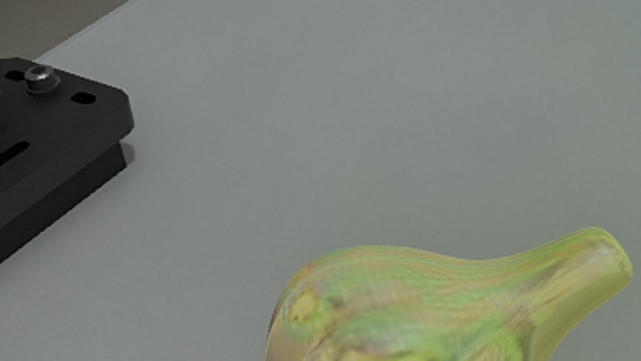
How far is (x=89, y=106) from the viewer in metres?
0.341

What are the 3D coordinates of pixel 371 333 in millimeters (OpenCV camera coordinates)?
(10, 29, 192)

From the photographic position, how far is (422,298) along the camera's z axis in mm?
200

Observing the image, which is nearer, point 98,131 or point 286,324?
point 286,324

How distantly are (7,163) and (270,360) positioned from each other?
0.489ft

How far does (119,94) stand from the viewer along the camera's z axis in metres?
0.345

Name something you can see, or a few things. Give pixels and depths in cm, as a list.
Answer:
- pale yellow garlic bulb (458, 350): 19.4 cm

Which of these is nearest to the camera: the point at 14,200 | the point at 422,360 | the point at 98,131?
the point at 422,360

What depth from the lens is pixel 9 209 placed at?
0.310m

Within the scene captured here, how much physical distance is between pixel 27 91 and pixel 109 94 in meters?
0.029

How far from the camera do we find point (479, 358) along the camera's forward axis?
7.69 inches

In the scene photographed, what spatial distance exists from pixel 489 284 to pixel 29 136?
0.603ft

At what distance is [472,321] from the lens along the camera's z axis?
197mm

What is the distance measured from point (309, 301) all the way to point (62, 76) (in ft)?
0.628

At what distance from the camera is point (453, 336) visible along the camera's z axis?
194 mm

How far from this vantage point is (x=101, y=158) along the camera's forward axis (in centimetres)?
34.1

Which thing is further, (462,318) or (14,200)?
(14,200)

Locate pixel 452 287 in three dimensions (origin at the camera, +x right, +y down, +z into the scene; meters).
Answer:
(0.026, 0.022, 0.203)
